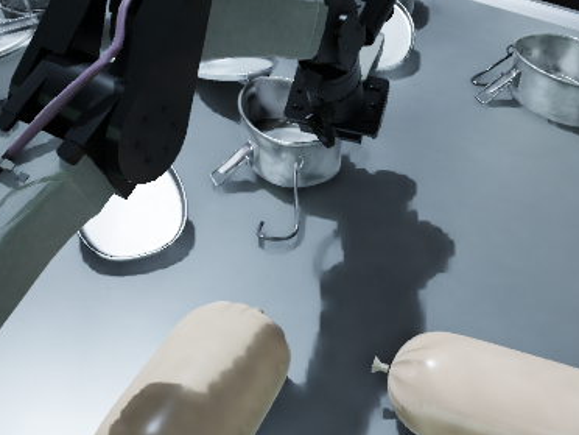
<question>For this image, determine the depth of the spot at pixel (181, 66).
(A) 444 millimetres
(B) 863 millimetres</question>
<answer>A</answer>
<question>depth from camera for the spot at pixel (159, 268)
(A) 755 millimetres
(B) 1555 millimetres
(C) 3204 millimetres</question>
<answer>A</answer>
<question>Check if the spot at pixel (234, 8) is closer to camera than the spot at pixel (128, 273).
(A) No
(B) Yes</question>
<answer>B</answer>
